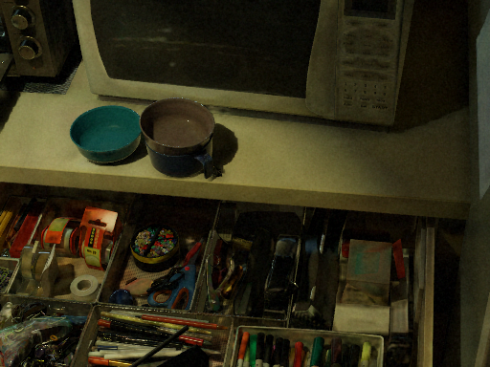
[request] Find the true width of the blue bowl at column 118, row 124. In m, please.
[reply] 0.12 m
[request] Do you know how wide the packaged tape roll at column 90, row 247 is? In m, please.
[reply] 0.06 m
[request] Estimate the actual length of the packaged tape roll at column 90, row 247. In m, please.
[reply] 0.11 m
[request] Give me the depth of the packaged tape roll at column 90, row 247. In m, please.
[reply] 1.55 m
